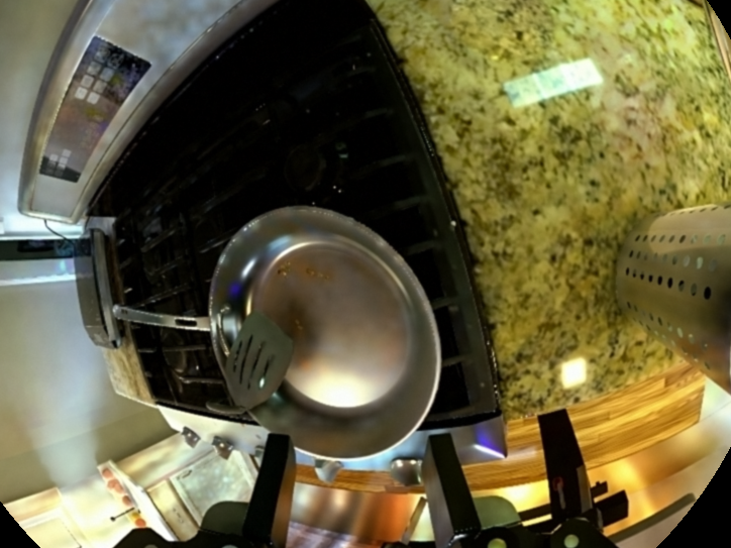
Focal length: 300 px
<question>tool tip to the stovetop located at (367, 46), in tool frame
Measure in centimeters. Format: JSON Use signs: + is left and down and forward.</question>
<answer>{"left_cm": -1.8, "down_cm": -25.0, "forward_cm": 26.9}</answer>
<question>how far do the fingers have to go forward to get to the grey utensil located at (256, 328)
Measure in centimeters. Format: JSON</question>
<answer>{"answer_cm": 21.8}</answer>
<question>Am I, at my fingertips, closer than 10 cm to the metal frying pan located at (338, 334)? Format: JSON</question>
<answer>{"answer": false}</answer>
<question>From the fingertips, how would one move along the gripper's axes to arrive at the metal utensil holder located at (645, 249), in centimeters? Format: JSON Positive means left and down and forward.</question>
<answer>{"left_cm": -23.7, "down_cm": -4.8, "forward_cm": 8.5}</answer>
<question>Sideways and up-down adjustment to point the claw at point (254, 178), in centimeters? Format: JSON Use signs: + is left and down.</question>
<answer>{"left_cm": 12.3, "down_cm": -9.4}</answer>
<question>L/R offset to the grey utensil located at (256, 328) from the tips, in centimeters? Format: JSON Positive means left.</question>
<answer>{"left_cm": 10.5}</answer>
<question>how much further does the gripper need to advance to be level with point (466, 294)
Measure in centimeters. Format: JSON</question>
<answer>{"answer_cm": 18.0}</answer>
